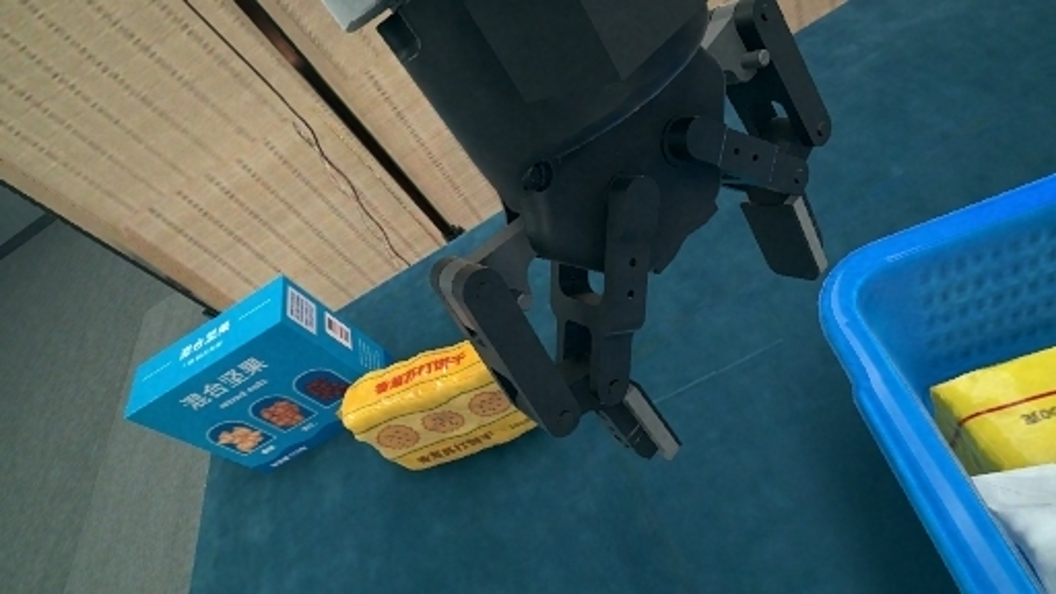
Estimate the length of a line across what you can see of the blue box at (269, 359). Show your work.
Real size ≈ 16.6 cm
Opposite edges: (203, 449), (315, 298)
Size in pixels = √((315 - 203)² + (449 - 298)²) = 188 px
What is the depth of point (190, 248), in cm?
100.4
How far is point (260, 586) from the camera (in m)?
0.454
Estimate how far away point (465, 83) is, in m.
0.125
